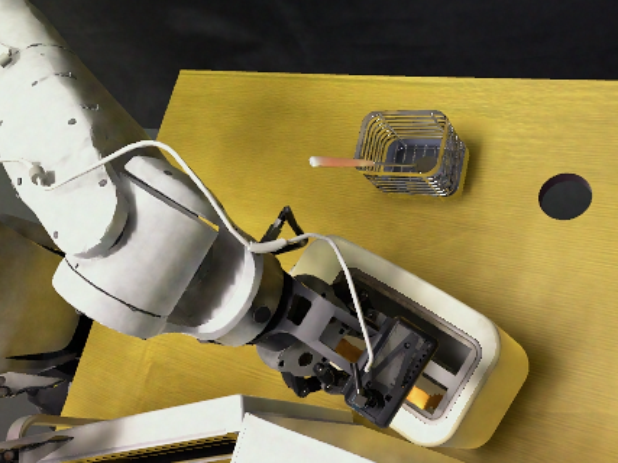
[INFO] the point at (91, 203)-the wire utensil holder at pixel (398, 152) closer to camera: point at (91, 203)
[INFO] the point at (255, 271) range from camera (millimeters): 416
[INFO] distant one of the point at (152, 321), the point at (94, 88): point at (94, 88)
[INFO] point-to-point distance the wire utensil holder at pixel (398, 152)–the point at (152, 321) (millimeters): 505
[INFO] estimated depth of the point at (377, 376) (millimeters): 406
